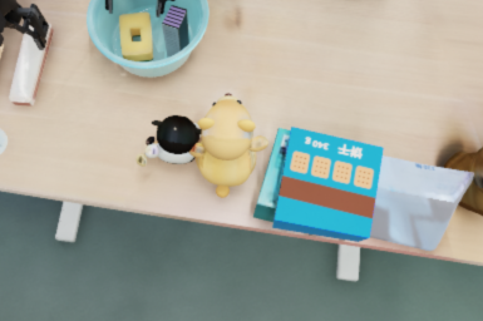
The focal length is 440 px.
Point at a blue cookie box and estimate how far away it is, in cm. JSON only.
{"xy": [330, 192], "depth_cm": 68.8}
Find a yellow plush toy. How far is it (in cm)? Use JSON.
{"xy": [233, 149], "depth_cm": 68.1}
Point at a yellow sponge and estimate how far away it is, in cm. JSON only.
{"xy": [132, 26], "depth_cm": 90.4}
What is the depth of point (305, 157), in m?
0.705
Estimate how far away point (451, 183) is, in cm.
70.4
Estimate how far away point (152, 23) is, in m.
0.938
